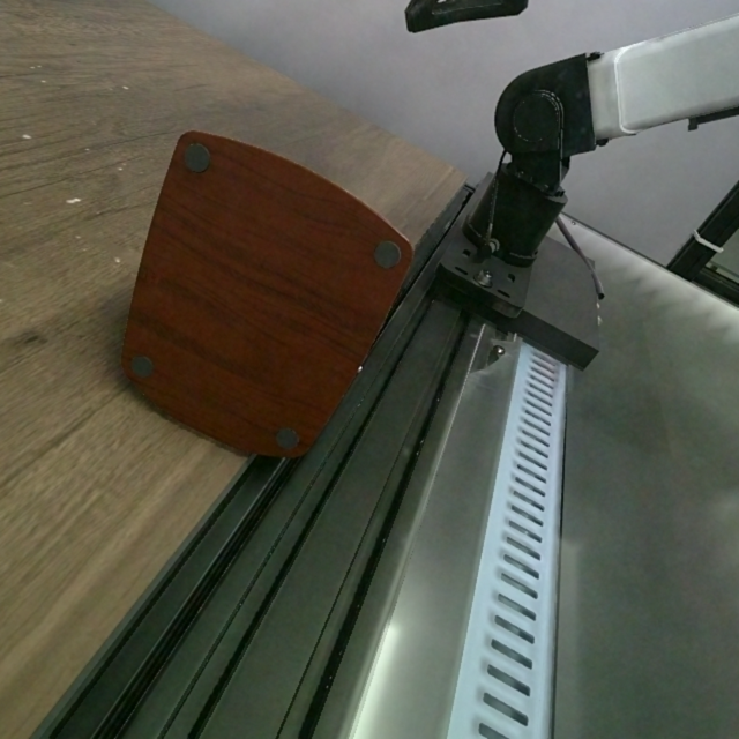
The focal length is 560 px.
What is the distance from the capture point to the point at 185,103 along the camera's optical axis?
20.14 inches

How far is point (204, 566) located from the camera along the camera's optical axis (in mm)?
209

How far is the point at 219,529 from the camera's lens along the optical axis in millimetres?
223

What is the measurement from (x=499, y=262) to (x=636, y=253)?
39.0cm

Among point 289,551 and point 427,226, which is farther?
point 427,226

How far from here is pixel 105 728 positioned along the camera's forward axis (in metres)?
0.163

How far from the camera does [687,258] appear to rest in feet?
2.325

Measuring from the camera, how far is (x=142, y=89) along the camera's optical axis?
1.629 feet

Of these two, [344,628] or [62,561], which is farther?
[344,628]

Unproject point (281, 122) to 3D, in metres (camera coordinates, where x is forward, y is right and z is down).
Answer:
(0.574, -0.091, -0.255)

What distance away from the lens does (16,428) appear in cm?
20.6

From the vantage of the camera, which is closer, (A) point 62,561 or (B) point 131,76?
(A) point 62,561

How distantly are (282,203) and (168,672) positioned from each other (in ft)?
0.506

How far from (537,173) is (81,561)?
37.3 centimetres

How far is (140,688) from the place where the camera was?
7.53 inches

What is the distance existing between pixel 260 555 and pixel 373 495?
6.1 cm

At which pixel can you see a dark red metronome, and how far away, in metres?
(230, 327), 0.215 metres

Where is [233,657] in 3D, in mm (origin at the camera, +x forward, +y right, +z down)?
(185, -45, 96)
